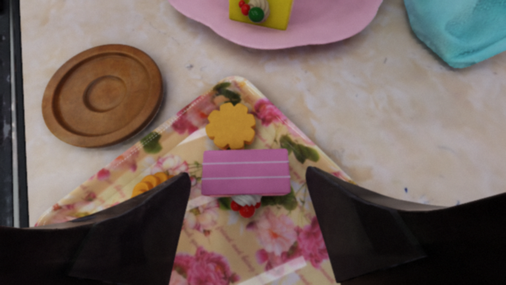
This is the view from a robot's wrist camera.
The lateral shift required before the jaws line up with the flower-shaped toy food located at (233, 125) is 1.1 centimeters to the left.
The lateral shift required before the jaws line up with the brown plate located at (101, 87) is 14.1 centimeters to the left.
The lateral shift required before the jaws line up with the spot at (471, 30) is 22.4 centimeters to the right.
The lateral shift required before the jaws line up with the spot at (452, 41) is 21.0 centimeters to the right.
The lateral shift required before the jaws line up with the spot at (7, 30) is 27.0 centimeters to the left.
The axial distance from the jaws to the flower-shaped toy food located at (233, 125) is 4.9 centimeters.
